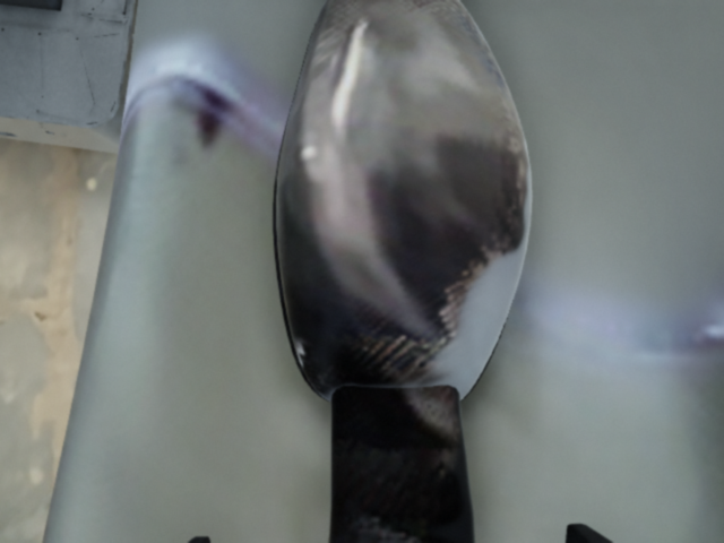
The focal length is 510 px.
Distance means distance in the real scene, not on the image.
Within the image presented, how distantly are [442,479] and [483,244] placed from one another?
0.047 metres

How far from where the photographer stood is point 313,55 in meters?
0.108

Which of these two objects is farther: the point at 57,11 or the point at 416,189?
the point at 57,11

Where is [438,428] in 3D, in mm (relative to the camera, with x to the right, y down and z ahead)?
(16, 33, 107)

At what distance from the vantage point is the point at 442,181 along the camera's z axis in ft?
0.317

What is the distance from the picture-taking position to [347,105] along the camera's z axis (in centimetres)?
9.8

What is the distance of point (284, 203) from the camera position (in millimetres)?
105

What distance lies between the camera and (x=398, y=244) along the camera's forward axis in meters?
0.098

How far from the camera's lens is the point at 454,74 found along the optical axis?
100 mm

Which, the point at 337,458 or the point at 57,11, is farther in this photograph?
the point at 57,11

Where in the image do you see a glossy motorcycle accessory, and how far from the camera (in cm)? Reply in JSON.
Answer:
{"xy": [421, 234], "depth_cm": 9.8}

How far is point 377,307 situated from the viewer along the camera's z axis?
0.337 ft

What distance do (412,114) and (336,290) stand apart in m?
0.037

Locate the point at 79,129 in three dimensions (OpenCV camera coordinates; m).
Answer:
(-0.476, -0.240, 0.834)

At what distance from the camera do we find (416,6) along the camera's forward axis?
10.8 centimetres

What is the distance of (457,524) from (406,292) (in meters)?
0.045

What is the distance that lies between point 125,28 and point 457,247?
3.013 feet

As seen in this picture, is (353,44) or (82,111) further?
(82,111)
